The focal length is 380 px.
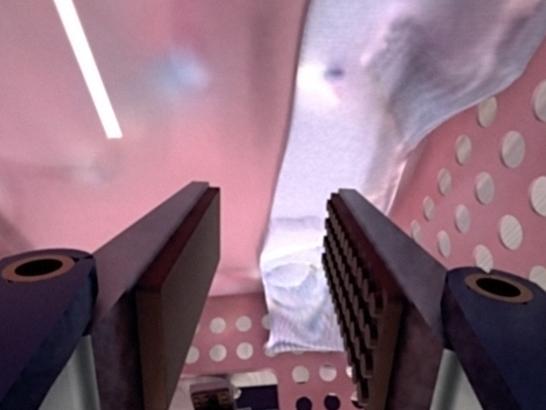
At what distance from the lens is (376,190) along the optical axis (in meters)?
0.152

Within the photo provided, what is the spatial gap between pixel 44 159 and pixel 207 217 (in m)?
0.088

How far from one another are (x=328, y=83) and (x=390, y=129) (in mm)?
30

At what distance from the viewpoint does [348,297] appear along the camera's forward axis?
67 mm

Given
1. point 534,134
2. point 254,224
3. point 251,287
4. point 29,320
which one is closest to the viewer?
point 29,320

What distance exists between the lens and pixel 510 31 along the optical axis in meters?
0.087

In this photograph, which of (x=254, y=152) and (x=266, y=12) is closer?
(x=266, y=12)

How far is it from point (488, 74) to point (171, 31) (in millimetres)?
81

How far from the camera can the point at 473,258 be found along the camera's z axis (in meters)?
0.116

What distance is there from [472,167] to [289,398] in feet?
0.496

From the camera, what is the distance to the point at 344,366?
20.7 cm

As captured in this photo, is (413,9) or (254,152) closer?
(413,9)

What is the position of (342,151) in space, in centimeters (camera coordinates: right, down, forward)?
(2.4, -1.8, 13.5)

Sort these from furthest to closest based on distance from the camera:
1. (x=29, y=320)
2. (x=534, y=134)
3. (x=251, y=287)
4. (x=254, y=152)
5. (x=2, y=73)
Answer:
(x=251, y=287) > (x=254, y=152) > (x=2, y=73) > (x=534, y=134) > (x=29, y=320)

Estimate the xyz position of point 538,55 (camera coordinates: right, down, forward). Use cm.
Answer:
(6.0, -3.3, 8.7)

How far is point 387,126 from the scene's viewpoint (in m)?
0.128

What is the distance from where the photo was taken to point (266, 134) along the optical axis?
133 millimetres

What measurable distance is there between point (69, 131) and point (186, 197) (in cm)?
6.8

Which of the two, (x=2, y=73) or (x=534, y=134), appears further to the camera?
(x=2, y=73)

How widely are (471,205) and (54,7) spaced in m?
0.124

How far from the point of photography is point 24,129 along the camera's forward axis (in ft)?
0.408

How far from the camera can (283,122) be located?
0.425ft

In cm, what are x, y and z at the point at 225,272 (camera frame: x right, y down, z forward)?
(-2.6, 3.7, 20.9)
